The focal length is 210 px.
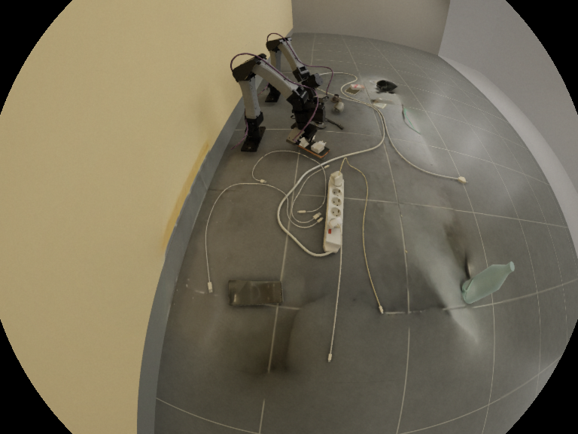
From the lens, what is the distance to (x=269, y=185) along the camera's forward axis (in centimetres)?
87.4

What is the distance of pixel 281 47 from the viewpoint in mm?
885

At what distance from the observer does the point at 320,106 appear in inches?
29.21

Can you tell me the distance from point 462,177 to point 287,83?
983 mm

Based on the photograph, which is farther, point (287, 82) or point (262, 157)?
point (262, 157)

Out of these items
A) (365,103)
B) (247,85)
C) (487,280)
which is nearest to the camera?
(487,280)

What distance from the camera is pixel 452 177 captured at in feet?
2.79

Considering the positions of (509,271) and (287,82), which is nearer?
(509,271)

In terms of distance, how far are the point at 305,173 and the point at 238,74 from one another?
0.50 metres

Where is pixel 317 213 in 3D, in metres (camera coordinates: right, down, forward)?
(0.109, -0.013, 0.790)

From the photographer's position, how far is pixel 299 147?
3.210ft

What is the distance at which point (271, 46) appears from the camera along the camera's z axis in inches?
35.51

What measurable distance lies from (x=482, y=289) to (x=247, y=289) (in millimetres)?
815

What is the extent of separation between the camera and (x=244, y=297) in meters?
0.63

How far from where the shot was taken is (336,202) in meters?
0.79

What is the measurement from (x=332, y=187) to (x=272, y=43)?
873 millimetres

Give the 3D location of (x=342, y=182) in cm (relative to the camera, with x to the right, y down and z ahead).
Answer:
(21.4, -13.8, 82.5)
